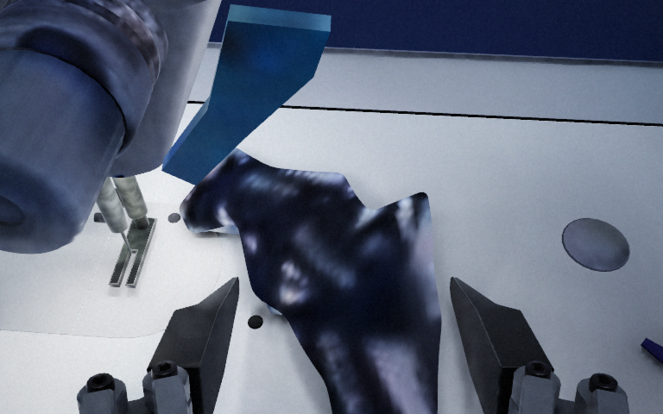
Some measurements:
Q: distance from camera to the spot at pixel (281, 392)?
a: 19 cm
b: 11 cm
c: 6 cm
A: a
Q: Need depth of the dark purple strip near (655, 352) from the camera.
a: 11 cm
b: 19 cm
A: b
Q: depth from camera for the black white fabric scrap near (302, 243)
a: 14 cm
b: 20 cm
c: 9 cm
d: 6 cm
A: b
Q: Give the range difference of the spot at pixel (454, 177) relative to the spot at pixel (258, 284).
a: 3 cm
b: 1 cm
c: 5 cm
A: c
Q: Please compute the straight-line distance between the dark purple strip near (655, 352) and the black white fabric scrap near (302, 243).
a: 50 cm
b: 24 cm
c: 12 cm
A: c
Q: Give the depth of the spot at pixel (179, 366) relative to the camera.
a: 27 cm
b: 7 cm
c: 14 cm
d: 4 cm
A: c
